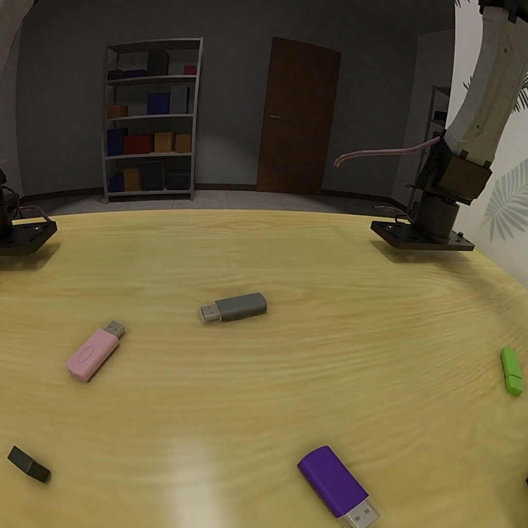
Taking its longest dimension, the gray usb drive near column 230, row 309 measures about 1.5 in.
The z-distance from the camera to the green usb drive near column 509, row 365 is 5.8 in.
